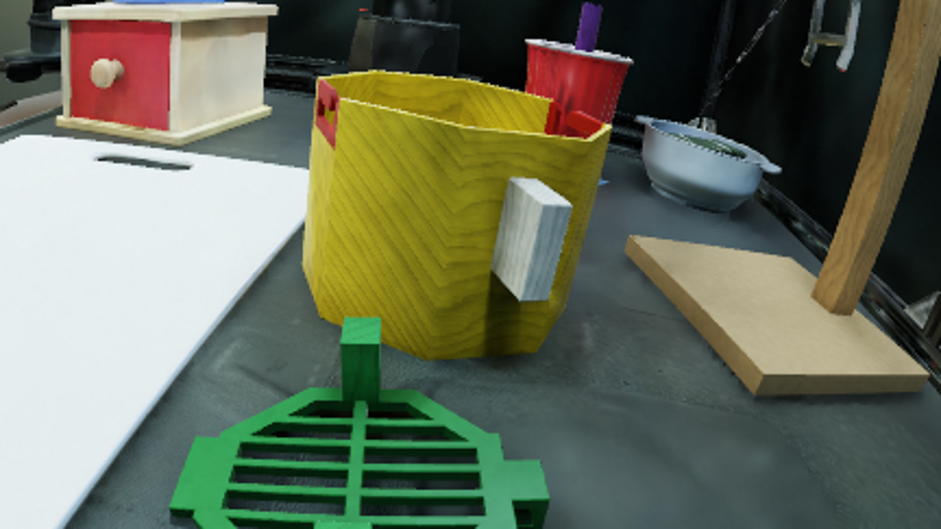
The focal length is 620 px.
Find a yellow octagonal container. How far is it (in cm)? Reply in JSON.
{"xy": [438, 255], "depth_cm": 21.7}
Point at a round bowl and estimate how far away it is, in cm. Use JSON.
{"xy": [661, 153], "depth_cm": 48.8}
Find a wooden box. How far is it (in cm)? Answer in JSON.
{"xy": [147, 48], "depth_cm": 42.8}
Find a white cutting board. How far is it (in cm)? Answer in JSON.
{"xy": [51, 277], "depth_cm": 24.4}
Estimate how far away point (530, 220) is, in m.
0.194
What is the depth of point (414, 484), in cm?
17.9
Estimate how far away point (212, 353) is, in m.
0.223
